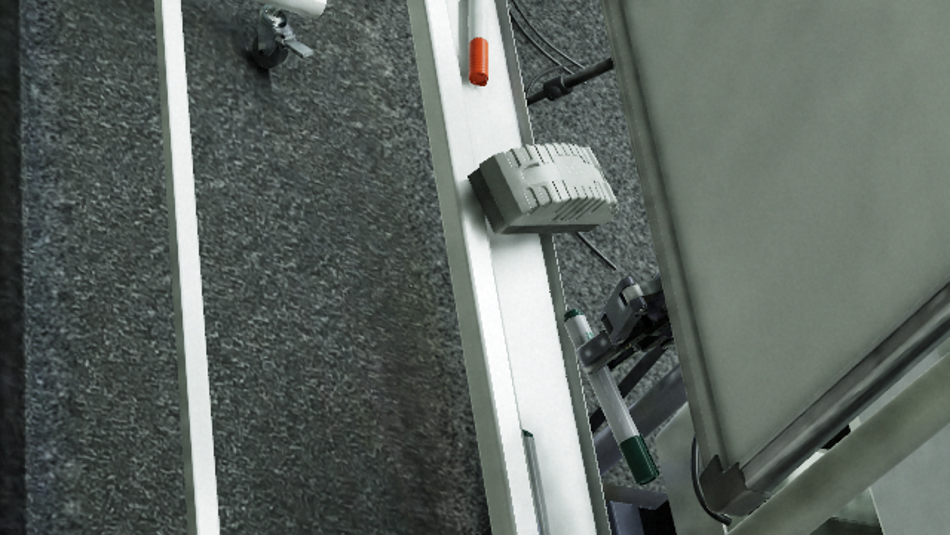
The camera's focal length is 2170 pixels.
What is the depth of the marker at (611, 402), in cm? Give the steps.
Real size ≈ 5.6 cm
Edge pixels: (597, 371), (627, 438)
Size in pixels = sqrt((627 - 597)^2 + (438 - 371)^2) = 73 px
Depth = focal length * real size / size in pixels = 2170 * 5.6 / 73 = 166.5 cm
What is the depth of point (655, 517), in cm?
249.9
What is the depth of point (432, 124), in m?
1.777
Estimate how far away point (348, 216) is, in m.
2.669
